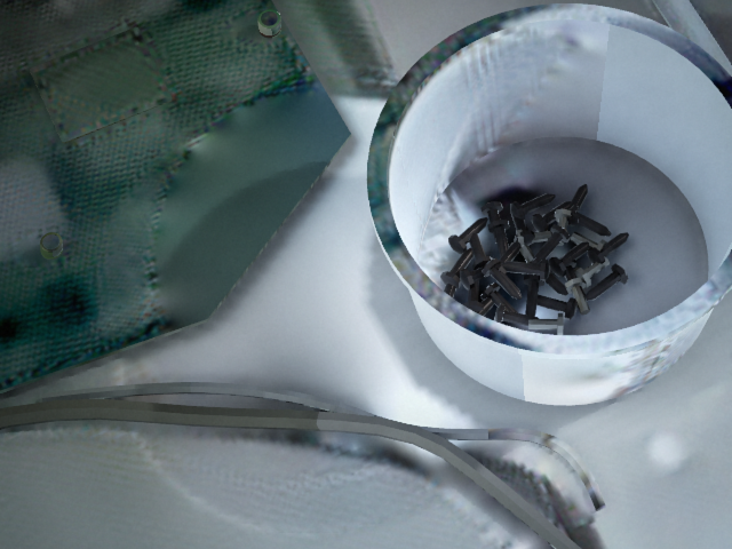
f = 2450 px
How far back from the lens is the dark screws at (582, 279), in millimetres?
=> 649
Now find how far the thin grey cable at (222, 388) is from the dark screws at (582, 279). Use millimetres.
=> 99
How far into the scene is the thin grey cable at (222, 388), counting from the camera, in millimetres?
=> 644
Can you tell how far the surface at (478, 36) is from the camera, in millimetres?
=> 632
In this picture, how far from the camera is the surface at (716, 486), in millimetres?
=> 628
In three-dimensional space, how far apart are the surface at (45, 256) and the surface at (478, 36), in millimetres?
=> 132
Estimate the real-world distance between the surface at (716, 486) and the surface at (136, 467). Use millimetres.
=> 150
